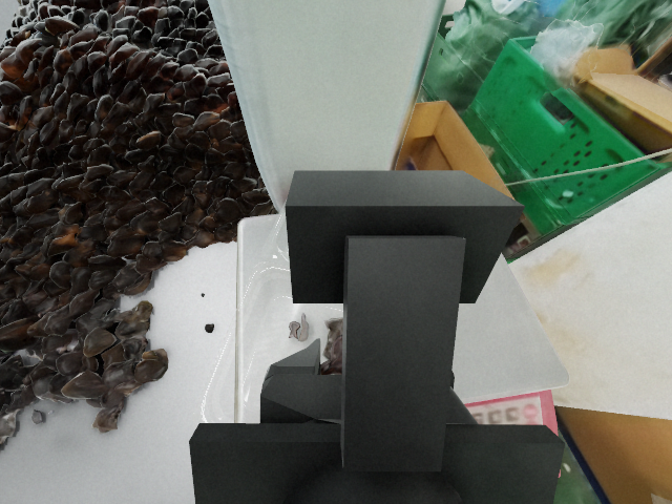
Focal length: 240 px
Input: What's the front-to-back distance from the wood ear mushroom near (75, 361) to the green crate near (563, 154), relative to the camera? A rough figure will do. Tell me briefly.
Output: 49 centimetres farther.
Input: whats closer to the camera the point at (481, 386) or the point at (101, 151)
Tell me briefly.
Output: The point at (481, 386) is the nearer one.
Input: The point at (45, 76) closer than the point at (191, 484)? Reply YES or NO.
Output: NO
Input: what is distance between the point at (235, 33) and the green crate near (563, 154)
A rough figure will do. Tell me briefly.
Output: Close to 93 centimetres.
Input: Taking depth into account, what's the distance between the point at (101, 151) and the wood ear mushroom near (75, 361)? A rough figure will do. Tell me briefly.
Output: Around 31 centimetres, point to point.
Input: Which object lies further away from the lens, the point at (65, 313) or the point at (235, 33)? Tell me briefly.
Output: That's the point at (65, 313).
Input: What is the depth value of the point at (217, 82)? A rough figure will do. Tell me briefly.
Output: I'd estimate 42 centimetres.
